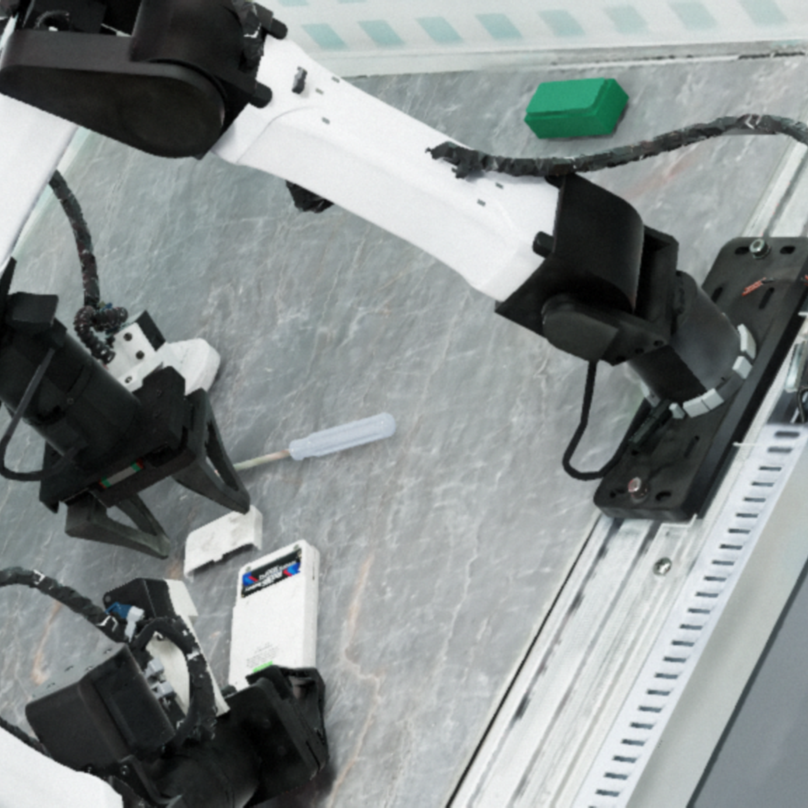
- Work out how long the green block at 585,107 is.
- 0.07 metres
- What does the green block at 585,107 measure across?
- 0.04 metres
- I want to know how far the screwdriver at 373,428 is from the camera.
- 2.29 metres
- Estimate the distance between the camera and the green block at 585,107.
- 2.36 metres
